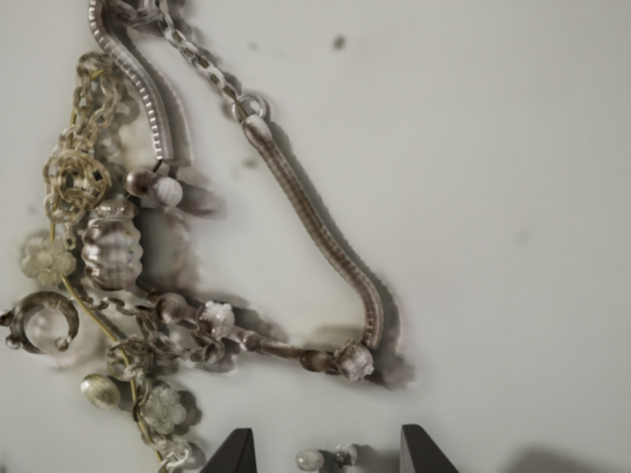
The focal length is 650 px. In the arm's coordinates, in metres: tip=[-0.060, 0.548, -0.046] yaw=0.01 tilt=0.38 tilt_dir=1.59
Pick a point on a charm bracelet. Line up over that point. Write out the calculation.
Charm bracelet: at (107, 236)
Going straight down, the gripper lands at: (328, 424)
Gap right in the picture ~ -0.037 m
Gap up in the picture ~ 0.038 m
Picture right, in the arm's axes = (cos(yaw), sin(yaw)) = (cos(0.01), sin(0.01)) = (1.000, 0.010)
Picture up, in the arm's axes = (-sin(yaw), cos(yaw)) = (-0.010, 1.000)
Move = gap right * picture right + gap up * picture up = -0.037 * (1.000, 0.010) + 0.038 * (-0.010, 1.000) = (-0.037, 0.038) m
Target = tip + move = (-0.060, 0.548) + (-0.037, 0.038) = (-0.097, 0.586) m
Distance to move = sqrt((-0.037)**2 + 0.038**2) = 0.053 m
Lined up before moving (within 0.02 m)? 0.053 >= 0.02, so no
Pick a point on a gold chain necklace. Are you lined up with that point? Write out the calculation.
Gold chain necklace: at (53, 263)
Going straight down, the gripper lands at: (328, 424)
Gap right in the picture ~ -0.050 m
Gap up in the picture ~ 0.033 m
Picture right, in the arm's axes = (cos(yaw), sin(yaw)) = (cos(0.01), sin(0.01)) = (1.000, 0.010)
Picture up, in the arm's axes = (-sin(yaw), cos(yaw)) = (-0.010, 1.000)
Move = gap right * picture right + gap up * picture up = -0.050 * (1.000, 0.010) + 0.033 * (-0.010, 1.000) = (-0.050, 0.033) m
Target = tip + move = (-0.060, 0.548) + (-0.050, 0.033) = (-0.110, 0.581) m
Distance to move = sqrt((-0.050)**2 + 0.033**2) = 0.060 m
Lined up (within 0.02 m)? 0.060 >= 0.02, so no
